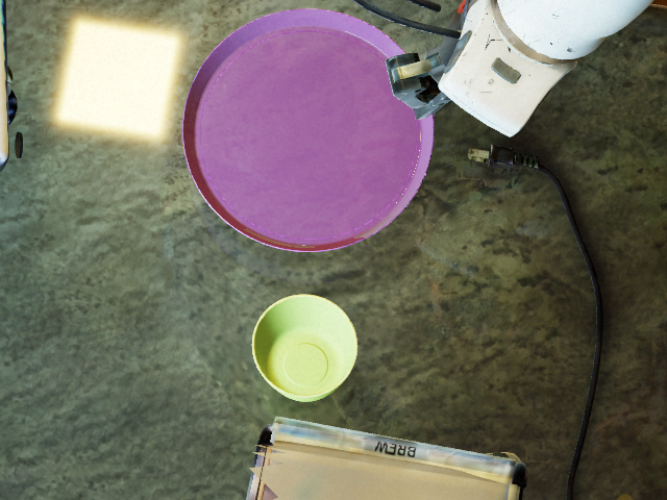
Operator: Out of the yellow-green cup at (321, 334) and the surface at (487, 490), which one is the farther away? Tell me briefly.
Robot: Farther: the yellow-green cup at (321, 334)
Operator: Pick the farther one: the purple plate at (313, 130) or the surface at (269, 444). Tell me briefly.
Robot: The purple plate at (313, 130) is more distant.
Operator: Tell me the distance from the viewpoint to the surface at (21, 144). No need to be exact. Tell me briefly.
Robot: Estimated at 2.0 m.
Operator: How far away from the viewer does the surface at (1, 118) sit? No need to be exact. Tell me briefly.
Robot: 2.0 m.
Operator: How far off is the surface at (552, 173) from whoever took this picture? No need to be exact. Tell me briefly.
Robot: Maybe 2.2 m.
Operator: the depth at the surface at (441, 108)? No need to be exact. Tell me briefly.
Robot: 2.2 m from the camera.
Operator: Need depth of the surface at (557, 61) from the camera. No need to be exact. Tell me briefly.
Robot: Approximately 2.0 m.
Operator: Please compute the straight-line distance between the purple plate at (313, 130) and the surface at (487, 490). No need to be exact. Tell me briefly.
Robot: Straight line: 0.4 m.
